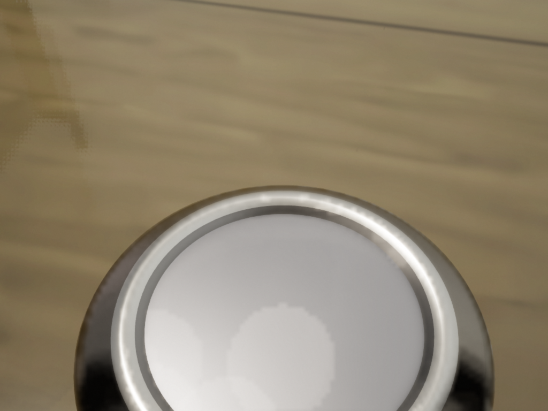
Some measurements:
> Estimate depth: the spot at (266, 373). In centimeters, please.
8.3 centimeters
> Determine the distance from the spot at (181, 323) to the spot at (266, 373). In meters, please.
0.015 meters
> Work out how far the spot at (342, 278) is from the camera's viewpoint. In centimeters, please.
9.4 centimeters
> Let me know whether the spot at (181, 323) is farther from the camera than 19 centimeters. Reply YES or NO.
NO
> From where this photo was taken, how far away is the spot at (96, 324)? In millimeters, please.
90 millimeters
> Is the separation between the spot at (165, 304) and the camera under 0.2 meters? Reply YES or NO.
YES
